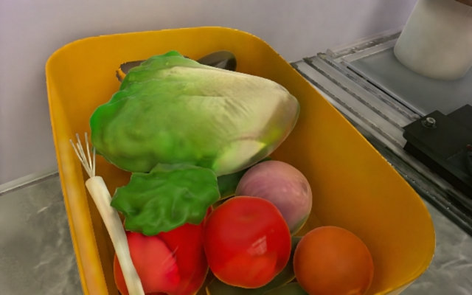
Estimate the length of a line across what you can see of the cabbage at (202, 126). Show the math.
Physical size ≈ 14.1 cm
Opposite edges: (111, 98), (275, 149)
Apparent size = √((275 − 111)² + (149 − 98)²) = 172 px
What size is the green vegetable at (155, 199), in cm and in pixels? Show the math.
Physical size ≈ 7.7 cm
Opposite edges: (115, 209), (217, 184)
Apparent size = √((217 − 115)² + (209 − 184)²) = 105 px
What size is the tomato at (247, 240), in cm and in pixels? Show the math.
Physical size ≈ 6.4 cm
Opposite edges: (247, 196), (247, 288)
Apparent size = 288 − 196 = 92 px
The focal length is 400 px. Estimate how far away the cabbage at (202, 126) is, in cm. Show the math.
Distance = focal length × physical size / apparent size = 400 × 14.1 / 172 = 32.8 cm
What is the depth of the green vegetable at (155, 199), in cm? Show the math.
Distance = focal length × physical size / apparent size = 400 × 7.7 / 105 = 29.3 cm
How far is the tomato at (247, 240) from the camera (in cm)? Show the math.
Distance = focal length × physical size / apparent size = 400 × 6.4 / 92 = 27.8 cm
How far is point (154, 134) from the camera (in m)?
0.30
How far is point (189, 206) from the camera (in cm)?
28.2
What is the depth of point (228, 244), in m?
0.26
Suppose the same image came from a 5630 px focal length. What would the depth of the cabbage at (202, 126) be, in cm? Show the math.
Distance = focal length × physical size / apparent size = 5630 × 14.1 / 172 = 461.5 cm
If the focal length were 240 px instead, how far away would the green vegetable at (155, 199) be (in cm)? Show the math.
Distance = focal length × physical size / apparent size = 240 × 7.7 / 105 = 17.6 cm
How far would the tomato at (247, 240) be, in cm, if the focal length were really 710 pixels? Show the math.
Distance = focal length × physical size / apparent size = 710 × 6.4 / 92 = 49.4 cm
